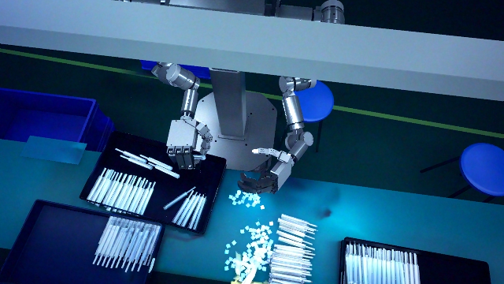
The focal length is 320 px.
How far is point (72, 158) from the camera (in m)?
1.405
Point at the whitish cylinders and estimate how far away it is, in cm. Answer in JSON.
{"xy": [128, 232], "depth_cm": 122.1}
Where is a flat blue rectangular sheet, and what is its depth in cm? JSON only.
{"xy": [74, 149], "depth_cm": 142.3}
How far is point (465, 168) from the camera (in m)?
1.791
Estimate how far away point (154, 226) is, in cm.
124.5
